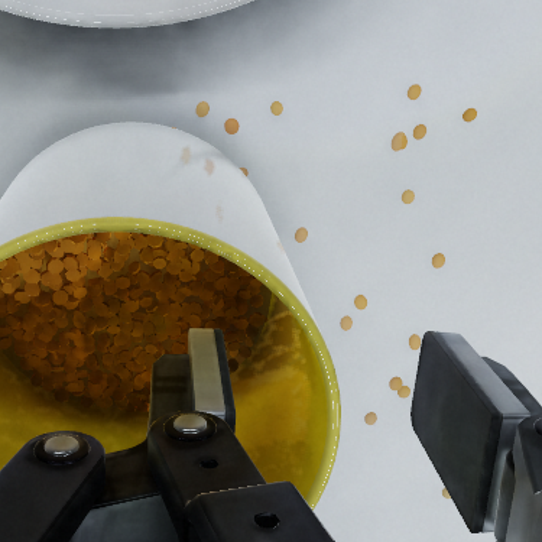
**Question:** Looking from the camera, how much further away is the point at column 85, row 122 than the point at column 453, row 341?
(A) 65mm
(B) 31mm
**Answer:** A

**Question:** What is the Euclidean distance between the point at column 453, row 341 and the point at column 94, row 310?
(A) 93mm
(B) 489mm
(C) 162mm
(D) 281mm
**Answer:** A

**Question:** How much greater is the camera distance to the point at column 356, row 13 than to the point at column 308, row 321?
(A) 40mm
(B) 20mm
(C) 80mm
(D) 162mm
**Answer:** C

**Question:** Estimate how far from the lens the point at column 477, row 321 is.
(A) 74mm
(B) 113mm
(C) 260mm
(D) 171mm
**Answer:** C

